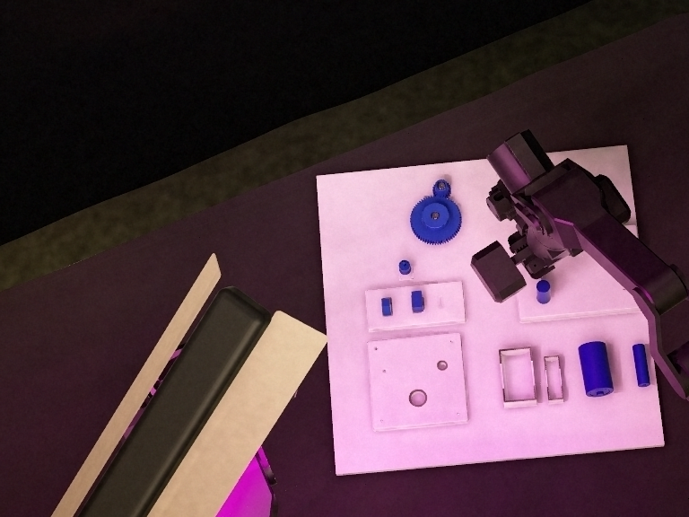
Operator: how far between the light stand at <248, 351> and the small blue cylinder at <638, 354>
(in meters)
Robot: 0.81
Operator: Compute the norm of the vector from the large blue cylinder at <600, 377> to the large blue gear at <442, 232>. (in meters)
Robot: 0.27
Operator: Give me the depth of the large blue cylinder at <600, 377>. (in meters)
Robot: 2.51
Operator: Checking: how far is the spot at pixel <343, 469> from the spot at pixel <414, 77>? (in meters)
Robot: 1.26
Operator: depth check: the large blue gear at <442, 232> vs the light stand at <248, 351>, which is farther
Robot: large blue gear
